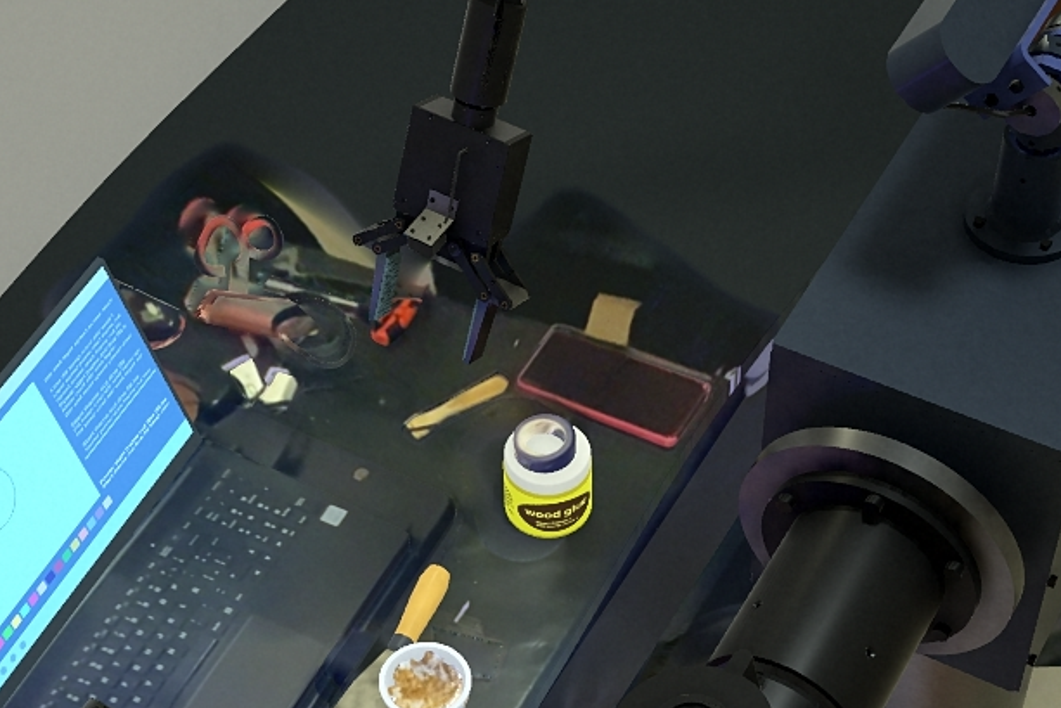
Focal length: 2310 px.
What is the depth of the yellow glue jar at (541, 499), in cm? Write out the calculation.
True span ≈ 7.6 cm
Edge pixels: (505, 503), (591, 494)
Span in the image = sqrt((591 - 505)^2 + (503 - 494)^2) = 86 px
Distance = focal length * true span / span in the image = 2310 * 7.6 / 86 = 204.1 cm
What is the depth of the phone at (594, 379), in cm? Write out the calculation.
True span ≈ 17.0 cm
Edge pixels: (533, 354), (695, 421)
Span in the image = sqrt((695 - 533)^2 + (421 - 354)^2) = 175 px
Distance = focal length * true span / span in the image = 2310 * 17.0 / 175 = 224.4 cm
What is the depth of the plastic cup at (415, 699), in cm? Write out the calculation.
True span ≈ 6.9 cm
Edge pixels: (382, 699), (468, 699)
Span in the image = 468 - 382 = 86 px
Distance = focal length * true span / span in the image = 2310 * 6.9 / 86 = 185.3 cm
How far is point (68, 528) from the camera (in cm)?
198.5
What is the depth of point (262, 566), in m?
2.02
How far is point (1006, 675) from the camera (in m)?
1.39
